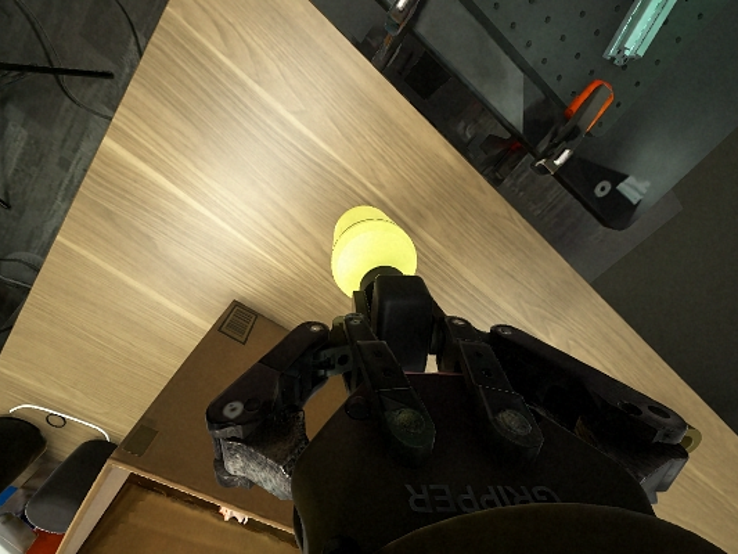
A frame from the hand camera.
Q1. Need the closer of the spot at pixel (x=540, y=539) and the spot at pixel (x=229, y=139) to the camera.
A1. spot at pixel (x=540, y=539)

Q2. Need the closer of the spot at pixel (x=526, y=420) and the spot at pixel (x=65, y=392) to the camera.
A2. spot at pixel (x=526, y=420)

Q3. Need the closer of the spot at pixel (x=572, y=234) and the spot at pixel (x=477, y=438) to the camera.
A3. spot at pixel (x=477, y=438)

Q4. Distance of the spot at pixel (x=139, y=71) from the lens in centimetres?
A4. 29.8

